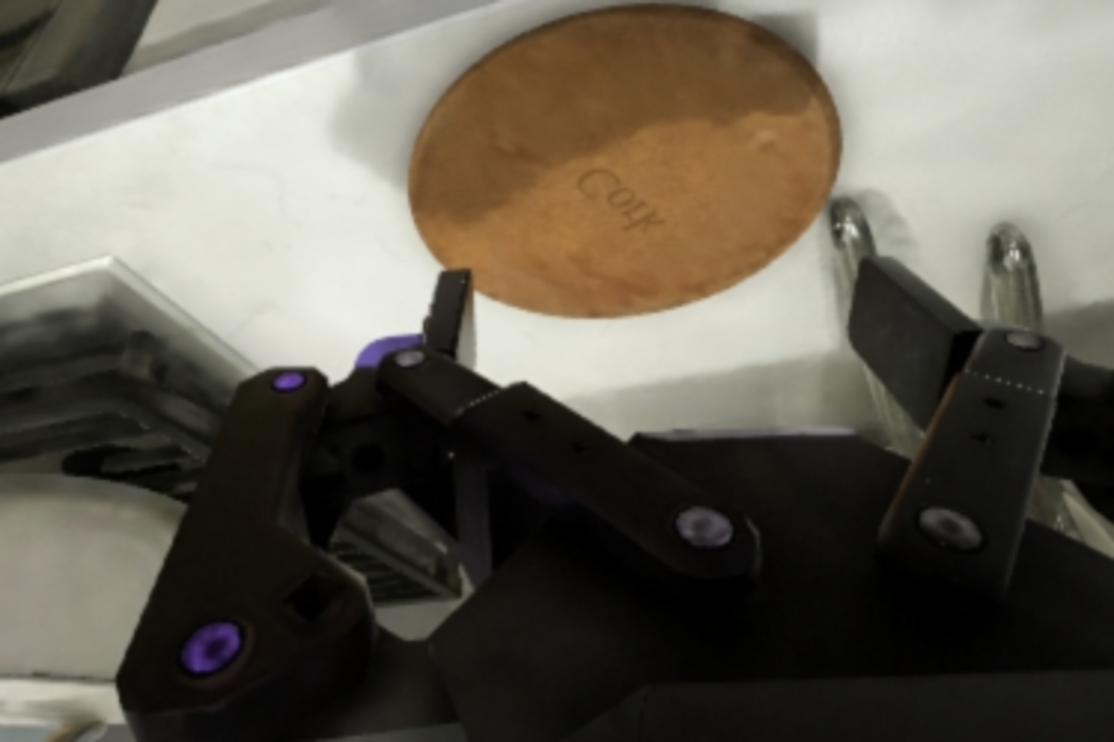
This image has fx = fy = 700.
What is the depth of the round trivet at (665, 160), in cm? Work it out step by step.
Physical size ≈ 17.7 cm
Endpoints: (411, 160), (839, 160)
Size in pixels = 839 - 411 = 428 px
Depth = focal length * physical size / size in pixels = 700 * 17.7 / 428 = 28.9 cm
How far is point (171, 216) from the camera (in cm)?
32.1
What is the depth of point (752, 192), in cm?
30.6
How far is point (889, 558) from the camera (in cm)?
7.5
